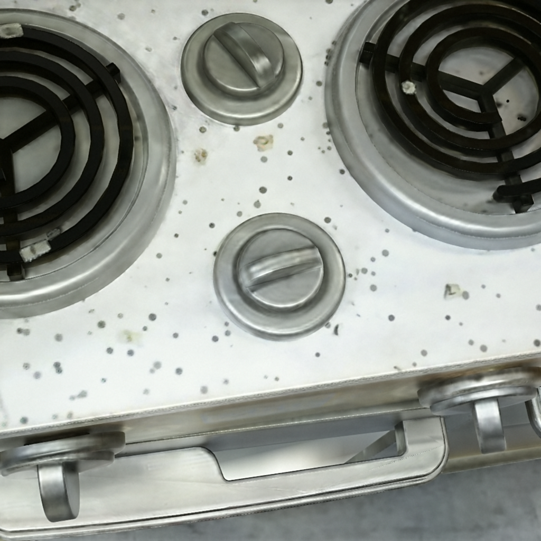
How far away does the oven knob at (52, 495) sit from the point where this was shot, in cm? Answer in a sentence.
The depth is 38.9 cm.

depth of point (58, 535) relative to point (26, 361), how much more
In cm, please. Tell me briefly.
Roughly 10.9 cm.

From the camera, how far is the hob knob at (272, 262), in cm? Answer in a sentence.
It's roughly 36.9 cm from the lens.

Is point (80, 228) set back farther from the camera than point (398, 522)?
No

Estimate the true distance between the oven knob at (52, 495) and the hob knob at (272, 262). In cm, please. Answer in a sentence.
The distance is about 13.1 cm.

